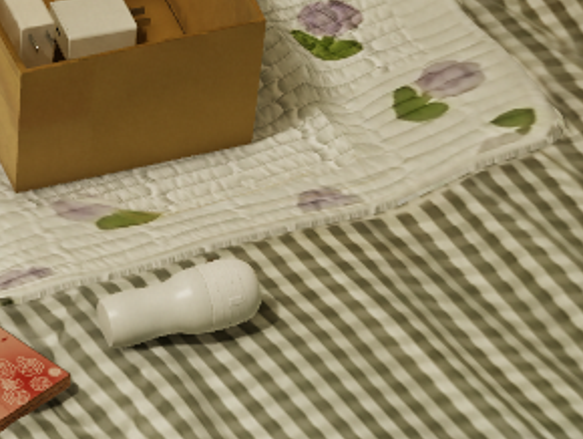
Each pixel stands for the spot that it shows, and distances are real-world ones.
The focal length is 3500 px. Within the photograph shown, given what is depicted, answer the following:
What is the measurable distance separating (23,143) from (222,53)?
15.1 cm

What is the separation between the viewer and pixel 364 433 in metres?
2.246

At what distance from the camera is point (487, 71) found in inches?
99.74

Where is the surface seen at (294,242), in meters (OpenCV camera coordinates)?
(0.002, 0.016, 2.392)

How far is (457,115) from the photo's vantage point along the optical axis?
2501mm

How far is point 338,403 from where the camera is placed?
2.264 m

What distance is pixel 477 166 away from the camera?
8.056 feet

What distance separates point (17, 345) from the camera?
2268 millimetres

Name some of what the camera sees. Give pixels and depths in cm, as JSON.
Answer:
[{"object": "brown cardboard box", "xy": [214, 71], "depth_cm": 242.6}, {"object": "white handheld appliance", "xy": [212, 303], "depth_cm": 228.1}]

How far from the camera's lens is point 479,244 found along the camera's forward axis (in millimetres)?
2411

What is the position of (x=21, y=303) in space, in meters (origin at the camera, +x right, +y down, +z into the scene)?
(-0.180, 0.055, 2.320)

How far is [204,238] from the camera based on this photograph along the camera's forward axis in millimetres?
2383

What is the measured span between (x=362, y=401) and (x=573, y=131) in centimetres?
32.1

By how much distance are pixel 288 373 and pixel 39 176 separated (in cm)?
26.0
